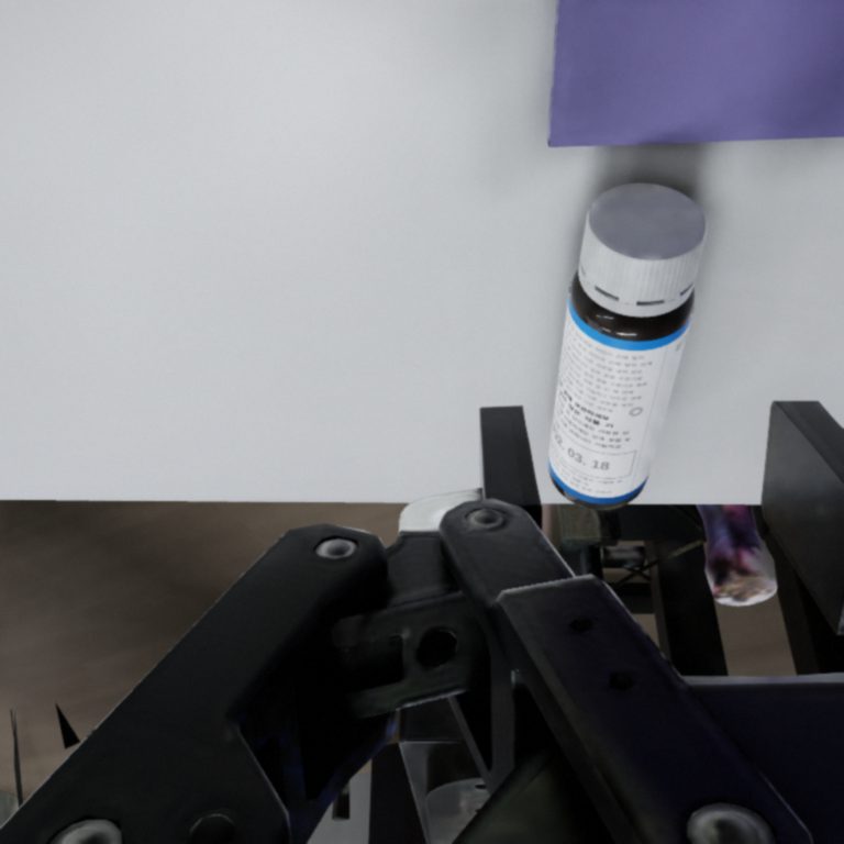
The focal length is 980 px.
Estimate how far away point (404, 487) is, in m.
0.27
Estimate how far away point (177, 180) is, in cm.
18.4
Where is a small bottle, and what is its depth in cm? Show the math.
Pixel: (618, 434)
Edge pixels: (557, 382), (669, 402)
Span in pixels = sqrt((669 - 557)^2 + (402 - 382)^2) = 114 px
Actual span: about 2.3 cm
Depth = focal length * actual span / span in pixels = 980 * 2.3 / 114 = 19.8 cm
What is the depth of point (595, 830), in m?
0.08
